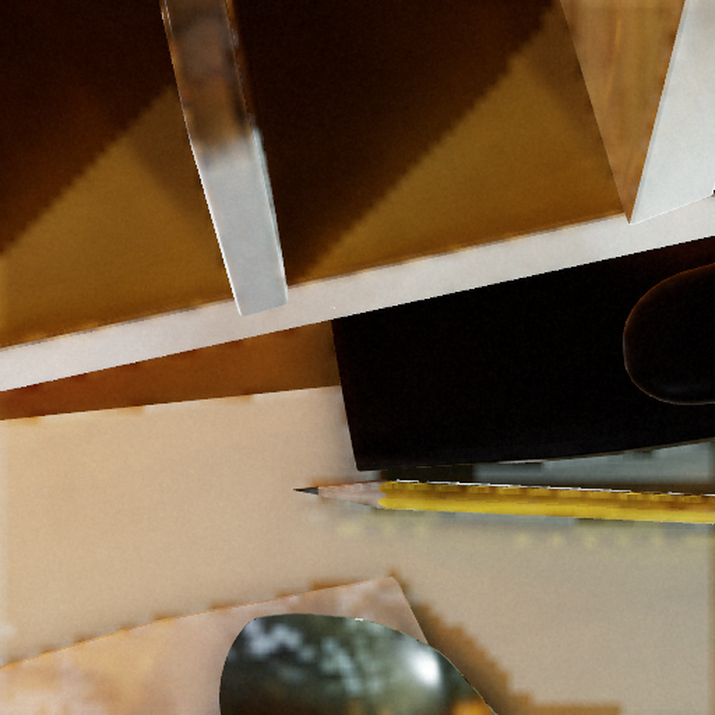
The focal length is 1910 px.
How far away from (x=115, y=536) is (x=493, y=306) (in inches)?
4.32

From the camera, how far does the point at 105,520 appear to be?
0.47m

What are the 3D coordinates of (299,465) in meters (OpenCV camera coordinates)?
(-0.014, 0.027, 0.478)

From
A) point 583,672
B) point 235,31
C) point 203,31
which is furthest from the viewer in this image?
point 583,672

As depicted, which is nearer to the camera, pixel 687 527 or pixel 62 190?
pixel 62 190

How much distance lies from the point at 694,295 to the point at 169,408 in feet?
0.44

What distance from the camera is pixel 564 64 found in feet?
1.10

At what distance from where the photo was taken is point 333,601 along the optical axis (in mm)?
463

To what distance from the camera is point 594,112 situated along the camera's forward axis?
332mm

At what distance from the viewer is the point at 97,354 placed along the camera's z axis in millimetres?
330

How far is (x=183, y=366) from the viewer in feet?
1.61

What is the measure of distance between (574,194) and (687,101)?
0.150ft

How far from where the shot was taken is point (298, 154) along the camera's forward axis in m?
0.33

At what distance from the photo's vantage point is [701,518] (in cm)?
46.5

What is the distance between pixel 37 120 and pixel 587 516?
0.624 ft

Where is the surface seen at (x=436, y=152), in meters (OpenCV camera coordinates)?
(0.014, -0.035, 0.331)

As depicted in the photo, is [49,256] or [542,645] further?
[542,645]
